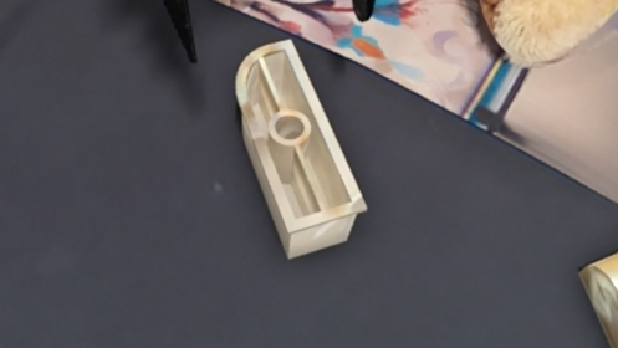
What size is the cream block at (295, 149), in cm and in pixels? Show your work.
True size ≈ 5.9 cm
Opposite edges: (258, 48), (331, 244)
Apparent size = √((331 − 258)² + (244 − 48)²) = 209 px
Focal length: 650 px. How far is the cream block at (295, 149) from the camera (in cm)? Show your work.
Distance from the camera = focal length × true size / apparent size = 650 × 5.9 / 209 = 18.3 cm
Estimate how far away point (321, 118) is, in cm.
17.4
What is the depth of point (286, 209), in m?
0.159
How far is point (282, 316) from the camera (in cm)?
16.9
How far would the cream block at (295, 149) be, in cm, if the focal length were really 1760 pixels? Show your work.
Distance from the camera = focal length × true size / apparent size = 1760 × 5.9 / 209 = 49.7 cm
